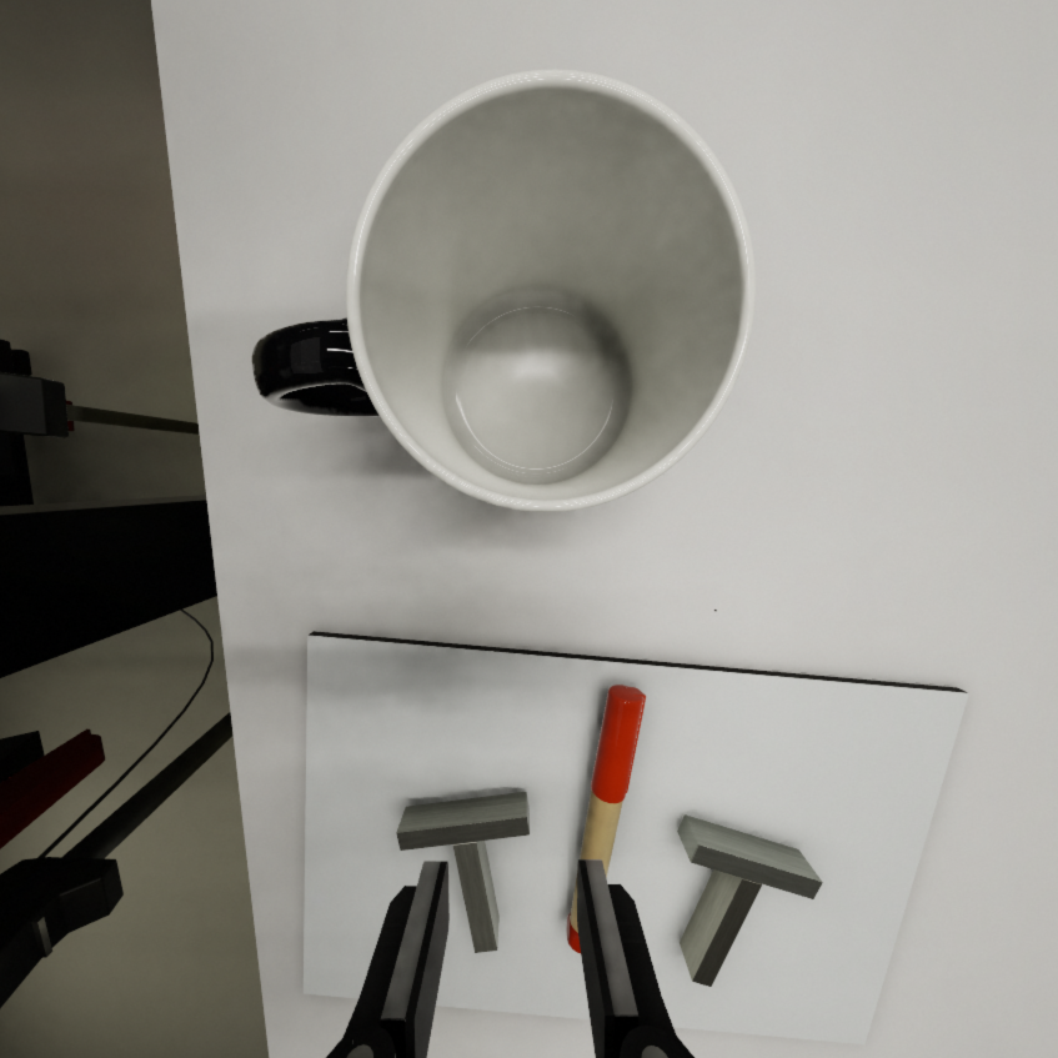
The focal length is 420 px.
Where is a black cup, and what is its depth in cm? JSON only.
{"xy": [490, 337], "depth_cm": 16.8}
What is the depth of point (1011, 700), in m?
0.20
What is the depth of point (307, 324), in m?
0.10
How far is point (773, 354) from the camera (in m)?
0.17
